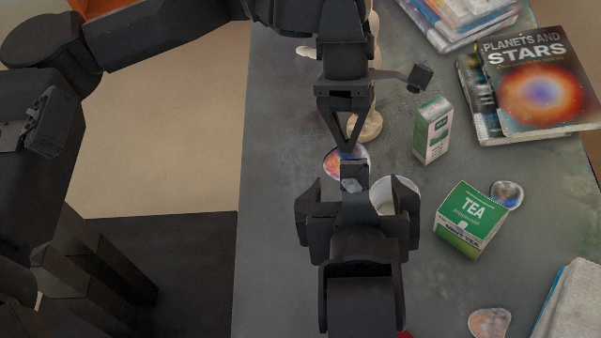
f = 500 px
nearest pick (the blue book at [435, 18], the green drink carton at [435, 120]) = The green drink carton
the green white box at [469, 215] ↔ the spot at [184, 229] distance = 0.941 meters
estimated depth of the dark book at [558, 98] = 0.887 meters
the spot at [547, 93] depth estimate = 0.895 meters
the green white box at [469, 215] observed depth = 0.763 meters
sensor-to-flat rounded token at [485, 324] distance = 0.743 meters
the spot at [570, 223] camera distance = 0.812 meters
